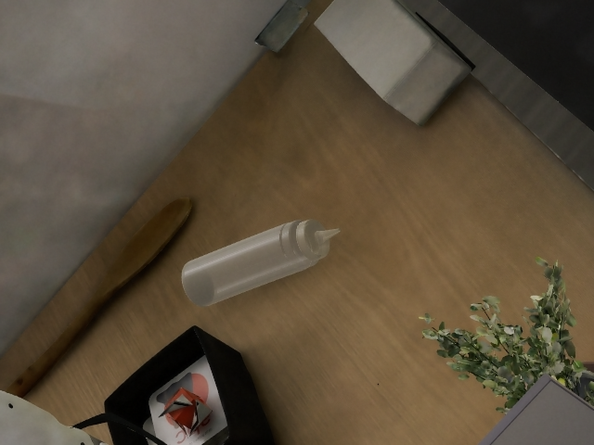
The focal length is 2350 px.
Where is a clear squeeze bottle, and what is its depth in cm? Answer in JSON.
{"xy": [226, 277], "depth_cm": 240.1}
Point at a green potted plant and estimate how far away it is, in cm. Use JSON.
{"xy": [549, 360], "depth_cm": 187.2}
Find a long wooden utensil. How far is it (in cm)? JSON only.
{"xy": [149, 242], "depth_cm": 256.2}
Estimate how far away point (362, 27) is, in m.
2.417
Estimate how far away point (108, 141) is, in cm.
260.3
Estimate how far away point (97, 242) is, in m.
2.658
